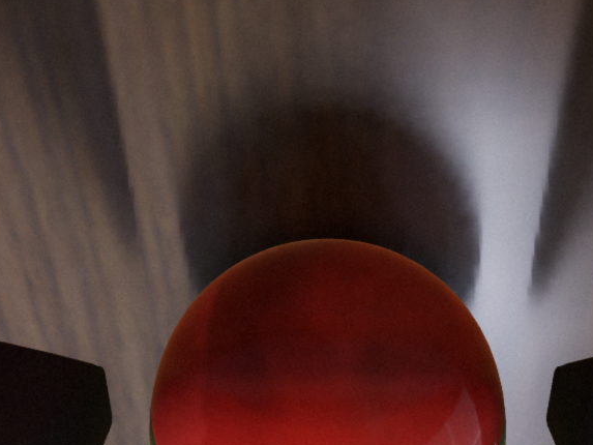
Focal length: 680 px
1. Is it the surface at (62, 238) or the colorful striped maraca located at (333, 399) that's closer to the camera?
colorful striped maraca located at (333, 399)
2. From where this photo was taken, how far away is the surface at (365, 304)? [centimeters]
9
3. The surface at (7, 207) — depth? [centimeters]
14
